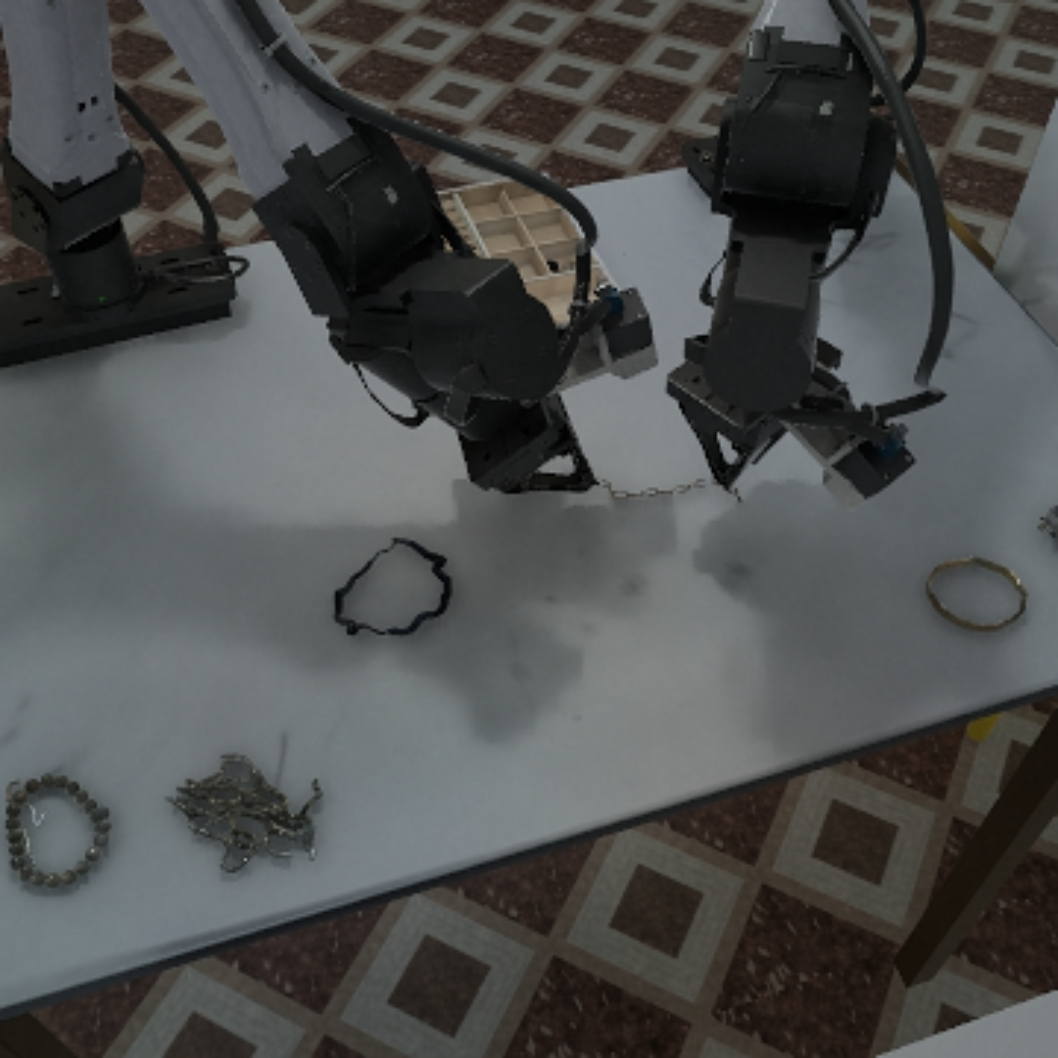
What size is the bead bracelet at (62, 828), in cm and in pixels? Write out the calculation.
Real size ≈ 5.5 cm
Opposite edges: (6, 836), (108, 822)
Apparent size = sqrt((108 - 6)^2 + (836 - 822)^2) = 103 px
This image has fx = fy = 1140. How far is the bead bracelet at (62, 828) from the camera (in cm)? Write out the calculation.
Depth = focal length * real size / apparent size = 1140 * 5.5 / 103 = 60.9 cm
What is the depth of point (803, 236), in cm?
59.3
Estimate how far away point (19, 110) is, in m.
0.740
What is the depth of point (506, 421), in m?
0.708
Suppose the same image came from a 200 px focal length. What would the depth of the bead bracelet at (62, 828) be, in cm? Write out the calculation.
Depth = focal length * real size / apparent size = 200 * 5.5 / 103 = 10.7 cm
